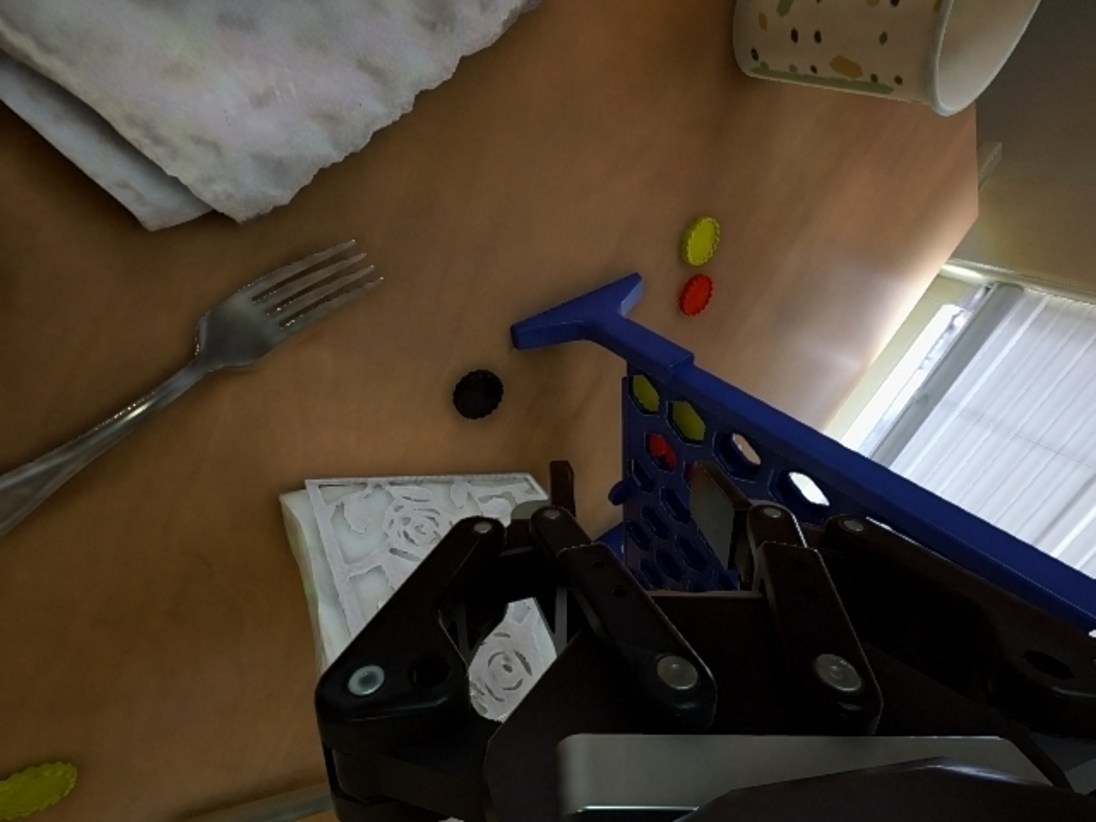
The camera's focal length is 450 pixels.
Ignore everything else; how wide is the black token at (480, 384)?
=> 0.032 metres.
Order the silver fork at (221, 343) and the yellow token at (23, 788) by distance to the camera: which is closest?
=> The silver fork.
